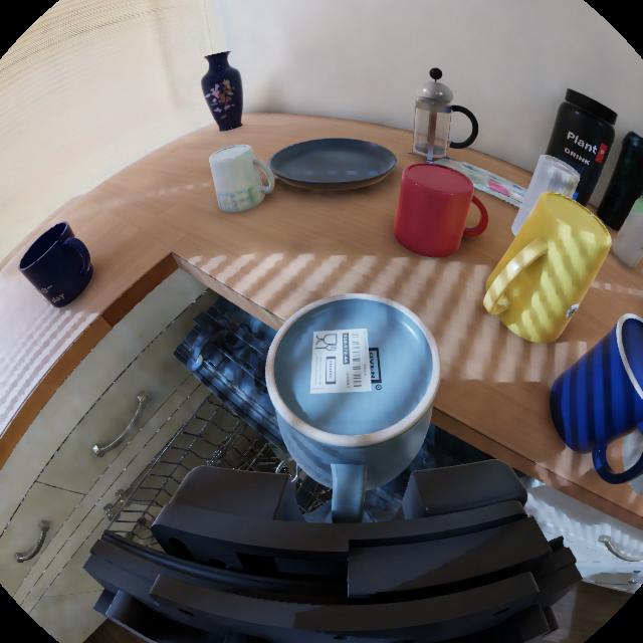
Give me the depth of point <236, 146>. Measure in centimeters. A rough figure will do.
Roughly 35 cm.
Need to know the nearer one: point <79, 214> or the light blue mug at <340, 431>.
The light blue mug at <340, 431> sits closer.
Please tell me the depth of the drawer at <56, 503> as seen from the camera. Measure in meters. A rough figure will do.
Close to 0.27 m.
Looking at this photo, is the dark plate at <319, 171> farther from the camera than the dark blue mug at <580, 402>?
Yes.
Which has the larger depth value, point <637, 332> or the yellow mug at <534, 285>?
The more distant is the yellow mug at <534, 285>.
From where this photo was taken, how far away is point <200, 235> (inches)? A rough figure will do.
It's roughly 14 in from the lens.
